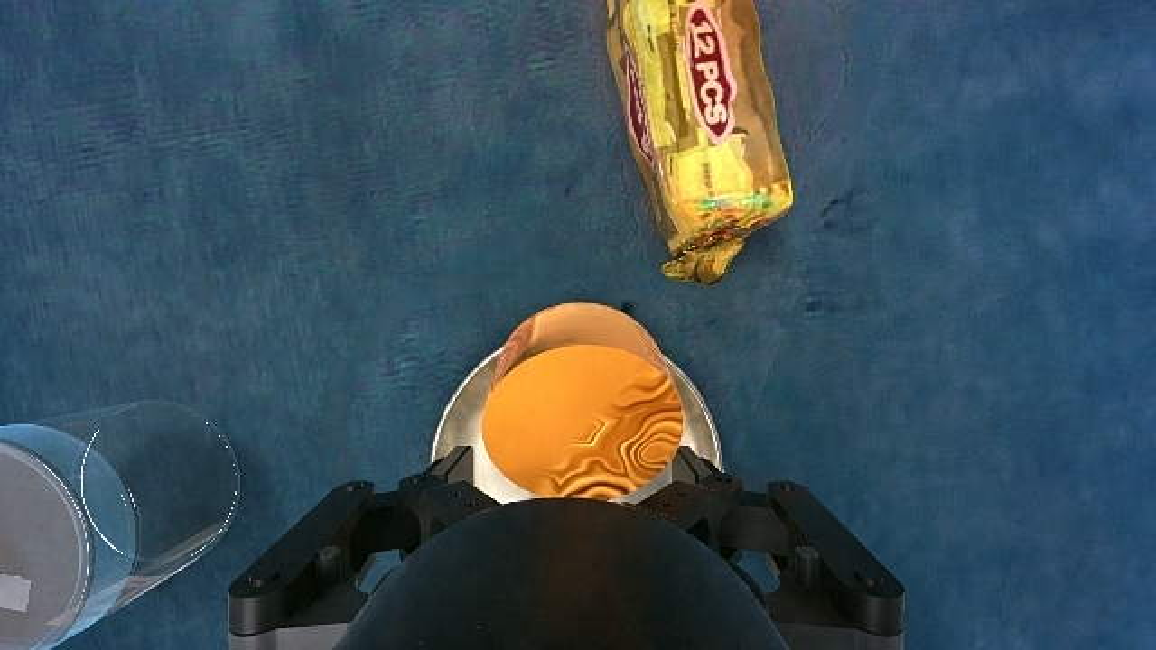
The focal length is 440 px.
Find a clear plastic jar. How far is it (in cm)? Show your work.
Location: (141, 443)
Edge pixels: (114, 406), (178, 572)
Apparent size = sqrt((178 - 114)^2 + (572 - 406)^2) = 178 px
True size ≈ 7.8 cm
Distance = focal length * true size / apparent size = 440 * 7.8 / 178 = 19.3 cm
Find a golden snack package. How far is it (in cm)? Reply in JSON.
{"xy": [714, 60], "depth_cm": 17.0}
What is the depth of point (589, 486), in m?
0.18
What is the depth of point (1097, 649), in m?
0.22
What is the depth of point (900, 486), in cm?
21.8
